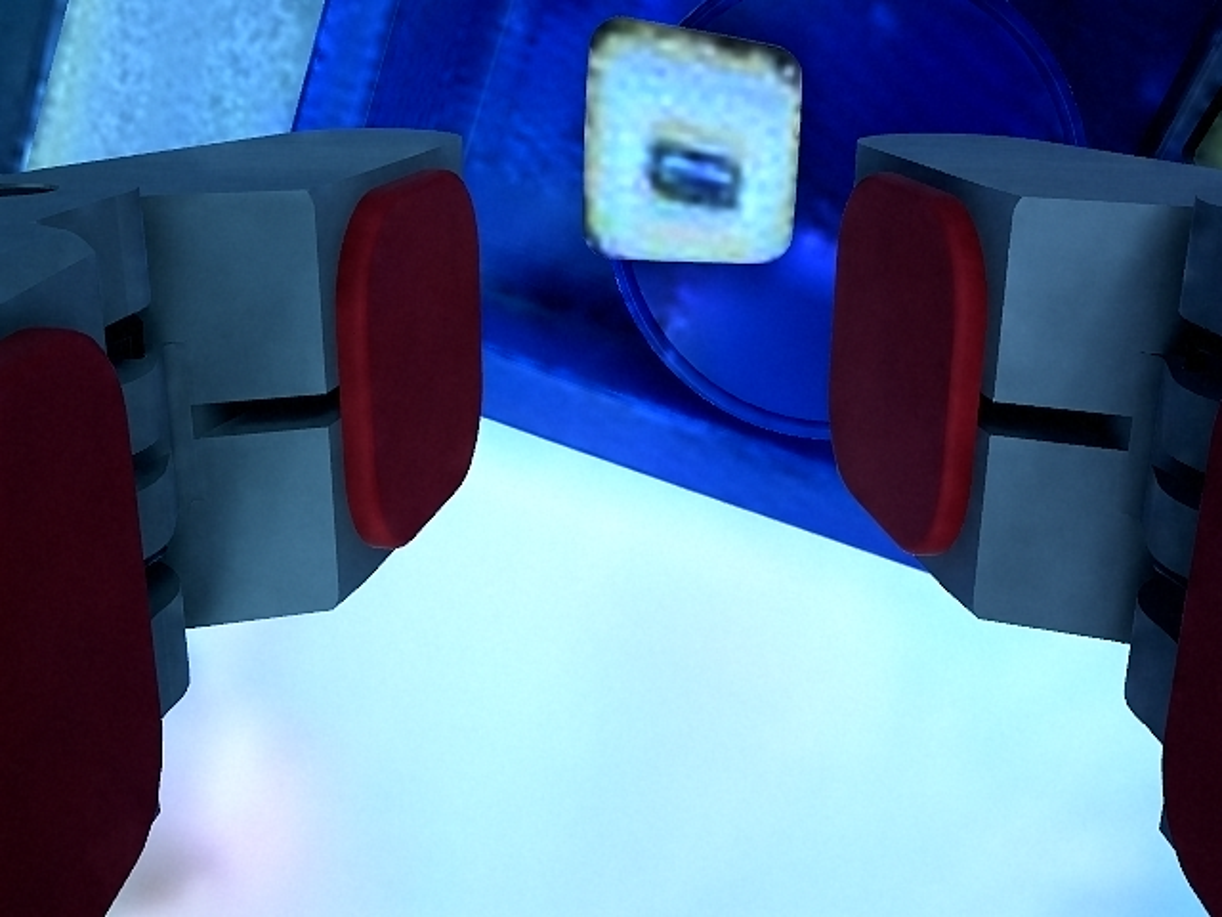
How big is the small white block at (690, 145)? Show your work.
Physical size ~ 3.0 cm
Edges: (685, 261), (696, 28)
Size in the image = sqrt((696 - 685)**2 + (261 - 28)**2) = 233 px
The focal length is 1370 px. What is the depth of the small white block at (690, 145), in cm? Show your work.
Depth = focal length * physical size / size in the image = 1370 * 3.0 / 233 = 17.6 cm
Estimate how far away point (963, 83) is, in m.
0.185
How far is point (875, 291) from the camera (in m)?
0.123
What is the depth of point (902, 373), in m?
0.117
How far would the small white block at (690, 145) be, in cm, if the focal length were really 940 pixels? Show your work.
Depth = focal length * physical size / size in the image = 940 * 3.0 / 233 = 12.1 cm
